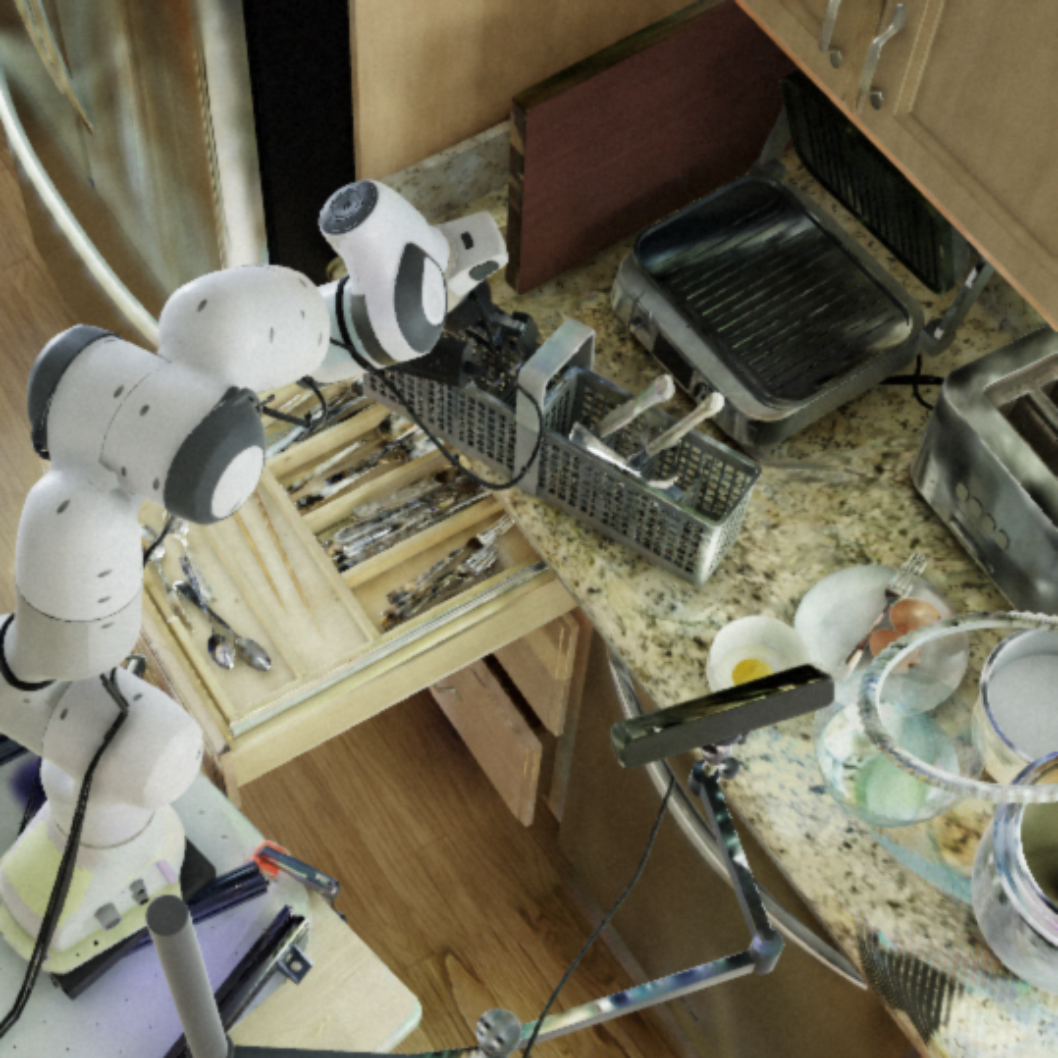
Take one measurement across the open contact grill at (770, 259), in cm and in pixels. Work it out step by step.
Actual size ≈ 31.1 cm
Edges: (706, 195), (888, 376)
Size in the image = √((888 - 706)² + (376 - 195)²) = 257 px
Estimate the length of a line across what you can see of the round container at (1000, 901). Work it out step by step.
Actual size ≈ 15.7 cm
Edges: (983, 836), (1038, 989)
Size in the image = √((1038 - 983)² + (989 - 836)²) = 163 px
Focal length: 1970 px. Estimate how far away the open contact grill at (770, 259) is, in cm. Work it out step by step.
Depth = focal length × actual size / size in the image = 1970 × 31.1 / 257 = 238.4 cm
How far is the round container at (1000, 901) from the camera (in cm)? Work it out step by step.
Depth = focal length × actual size / size in the image = 1970 × 15.7 / 163 = 189.7 cm
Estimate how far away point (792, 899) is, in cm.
215.9
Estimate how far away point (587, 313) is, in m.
2.418
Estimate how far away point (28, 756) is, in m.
2.253
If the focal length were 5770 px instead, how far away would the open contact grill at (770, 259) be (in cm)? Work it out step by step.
Depth = focal length × actual size / size in the image = 5770 × 31.1 / 257 = 698.2 cm
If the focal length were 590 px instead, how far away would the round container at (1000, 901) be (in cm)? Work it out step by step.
Depth = focal length × actual size / size in the image = 590 × 15.7 / 163 = 56.8 cm
